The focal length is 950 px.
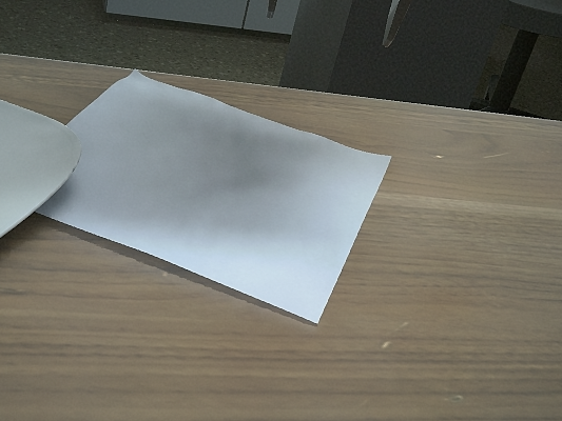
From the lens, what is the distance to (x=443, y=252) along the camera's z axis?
45.3 centimetres

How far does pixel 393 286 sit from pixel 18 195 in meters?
0.165

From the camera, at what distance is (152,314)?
367 mm

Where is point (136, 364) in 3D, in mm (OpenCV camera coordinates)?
(-52, 56, 342)

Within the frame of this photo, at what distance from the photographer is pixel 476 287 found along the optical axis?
1.423 ft

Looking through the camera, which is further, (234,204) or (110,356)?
(234,204)

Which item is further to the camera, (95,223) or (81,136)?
(81,136)

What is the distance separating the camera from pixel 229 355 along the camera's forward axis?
0.358 m

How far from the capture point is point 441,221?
1.562 ft

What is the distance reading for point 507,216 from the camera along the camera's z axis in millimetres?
496

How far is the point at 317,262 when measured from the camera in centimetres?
41.8

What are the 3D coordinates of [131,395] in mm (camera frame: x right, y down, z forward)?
(-52, 64, 329)

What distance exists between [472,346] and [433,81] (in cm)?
50.1

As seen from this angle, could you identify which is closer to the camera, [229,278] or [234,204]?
[229,278]

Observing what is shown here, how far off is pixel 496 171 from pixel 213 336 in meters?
0.236

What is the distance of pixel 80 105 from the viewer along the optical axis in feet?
1.609

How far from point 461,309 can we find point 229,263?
0.341ft
